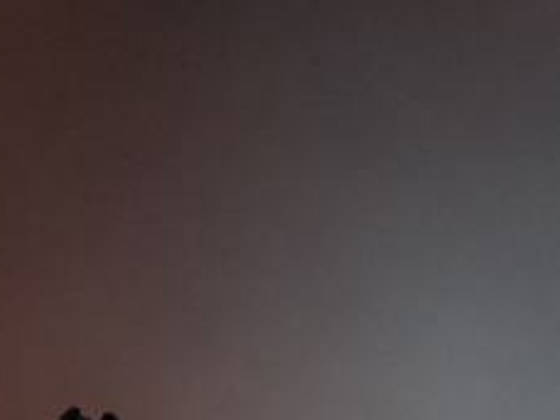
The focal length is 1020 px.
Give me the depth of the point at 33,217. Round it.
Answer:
roughly 15 cm
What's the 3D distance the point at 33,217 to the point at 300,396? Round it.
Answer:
roughly 5 cm
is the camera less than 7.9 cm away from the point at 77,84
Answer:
no
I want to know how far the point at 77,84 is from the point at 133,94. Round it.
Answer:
roughly 1 cm
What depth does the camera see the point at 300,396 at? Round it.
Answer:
roughly 14 cm
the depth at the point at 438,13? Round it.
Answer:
roughly 18 cm
